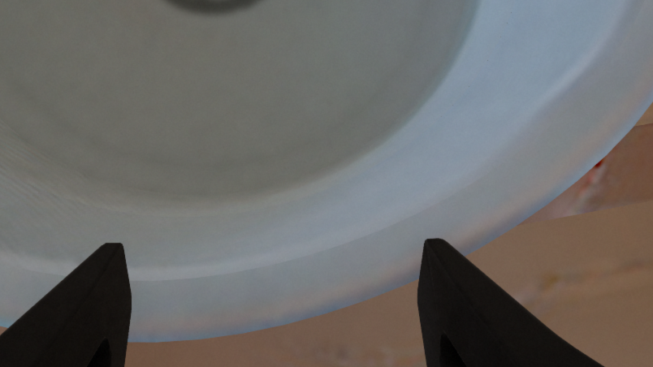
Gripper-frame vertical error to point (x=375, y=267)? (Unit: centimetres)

Down 2.3 cm.

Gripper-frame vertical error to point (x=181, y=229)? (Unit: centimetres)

Down 4.2 cm.

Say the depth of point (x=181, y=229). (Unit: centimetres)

18.0 cm.

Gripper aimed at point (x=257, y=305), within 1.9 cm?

No.

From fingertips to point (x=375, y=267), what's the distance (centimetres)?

4.0 cm.

